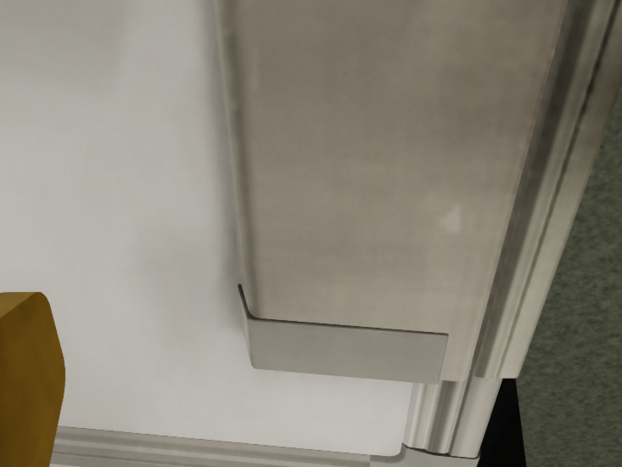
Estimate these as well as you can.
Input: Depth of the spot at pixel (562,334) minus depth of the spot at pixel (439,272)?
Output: 950 millimetres
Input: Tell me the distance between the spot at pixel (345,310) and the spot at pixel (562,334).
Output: 1022 millimetres
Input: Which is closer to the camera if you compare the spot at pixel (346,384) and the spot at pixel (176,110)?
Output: the spot at pixel (176,110)
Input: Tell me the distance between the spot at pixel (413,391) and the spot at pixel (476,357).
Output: 23 millimetres
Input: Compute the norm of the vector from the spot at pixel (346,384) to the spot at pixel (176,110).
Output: 73 millimetres
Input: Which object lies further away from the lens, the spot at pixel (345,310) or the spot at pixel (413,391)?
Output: the spot at pixel (413,391)
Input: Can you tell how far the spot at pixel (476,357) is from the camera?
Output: 130 millimetres
